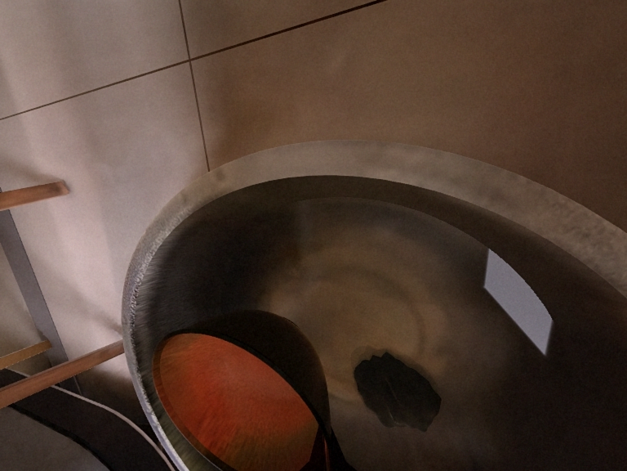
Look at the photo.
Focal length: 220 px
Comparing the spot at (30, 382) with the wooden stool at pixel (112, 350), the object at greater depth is the wooden stool at pixel (112, 350).
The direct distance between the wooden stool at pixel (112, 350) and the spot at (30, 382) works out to 0.083 m.
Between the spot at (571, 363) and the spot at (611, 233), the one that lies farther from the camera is the spot at (571, 363).
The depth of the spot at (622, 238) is 0.076 m.
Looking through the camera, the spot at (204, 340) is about 0.160 m away.
